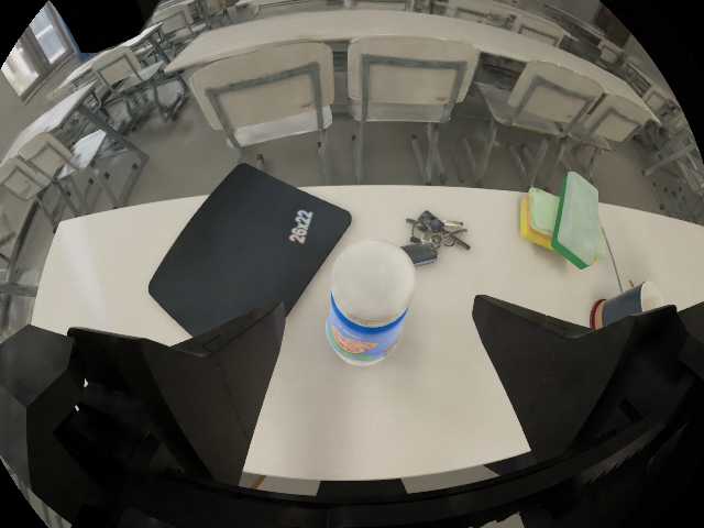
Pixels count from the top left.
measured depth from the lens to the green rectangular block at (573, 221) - 29 centimetres
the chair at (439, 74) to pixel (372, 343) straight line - 94 centimetres
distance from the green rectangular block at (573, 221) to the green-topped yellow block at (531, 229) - 7 centimetres
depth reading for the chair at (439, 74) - 74 centimetres
